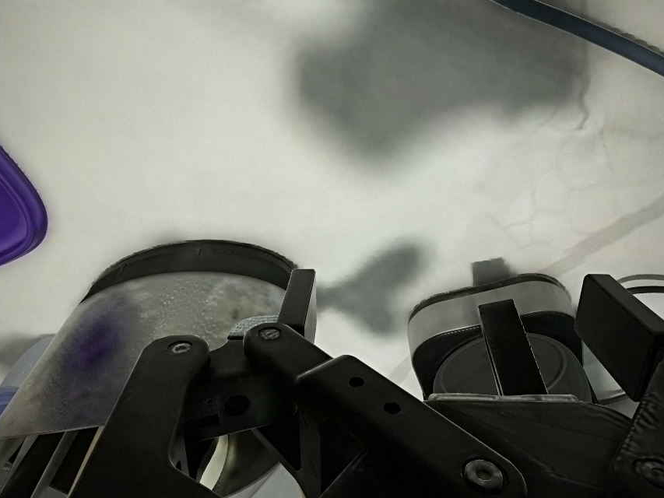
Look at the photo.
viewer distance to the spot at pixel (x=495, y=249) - 38.3 centimetres
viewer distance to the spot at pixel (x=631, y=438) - 7.3 centimetres
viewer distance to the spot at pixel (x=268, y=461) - 32.1 centimetres
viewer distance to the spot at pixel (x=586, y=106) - 30.3 centimetres
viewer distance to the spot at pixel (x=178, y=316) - 31.3 centimetres
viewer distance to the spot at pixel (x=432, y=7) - 26.8 centimetres
